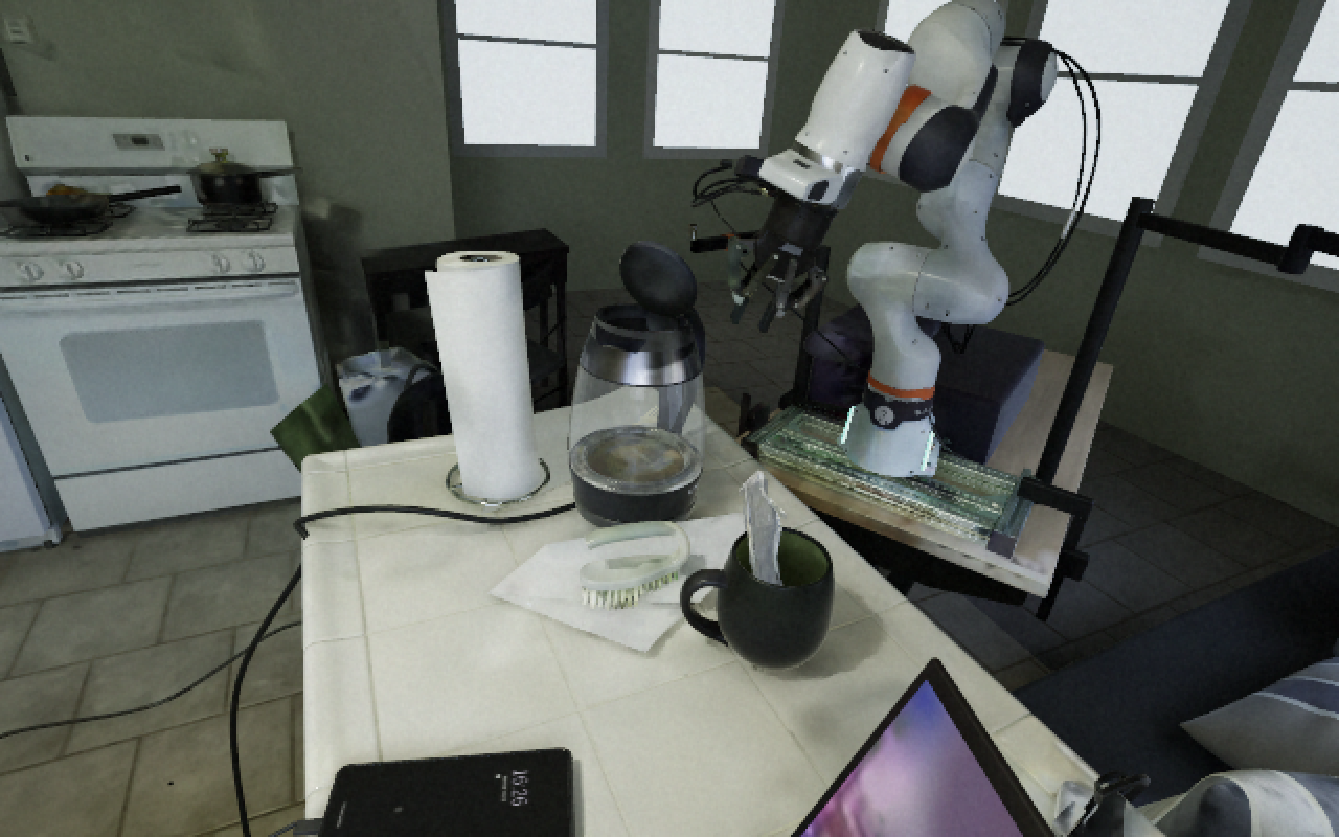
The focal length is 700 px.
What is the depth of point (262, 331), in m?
2.120
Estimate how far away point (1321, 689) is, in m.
1.127
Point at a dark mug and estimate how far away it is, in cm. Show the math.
Pixel: (764, 622)
Edge pixels: (731, 648), (802, 531)
Apparent span = √((802 − 731)² + (648 − 531)²) = 137 px
True span ≈ 12.2 cm
Depth = focal length × true span ÷ apparent span = 700 × 12.2 ÷ 137 = 62.3 cm
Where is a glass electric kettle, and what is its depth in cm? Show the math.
Pixel: (645, 367)
Edge pixels: (575, 380), (702, 383)
Apparent span = √((702 − 575)² + (383 − 380)²) = 127 px
True span ≈ 13.8 cm
Depth = focal length × true span ÷ apparent span = 700 × 13.8 ÷ 127 = 76.1 cm
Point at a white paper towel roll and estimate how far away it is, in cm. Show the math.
Pixel: (486, 402)
Edge pixels: (443, 378), (529, 370)
Apparent span = √((529 − 443)² + (378 − 370)²) = 86 px
True span ≈ 9.5 cm
Depth = focal length × true span ÷ apparent span = 700 × 9.5 ÷ 86 = 77.3 cm
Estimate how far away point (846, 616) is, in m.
0.702
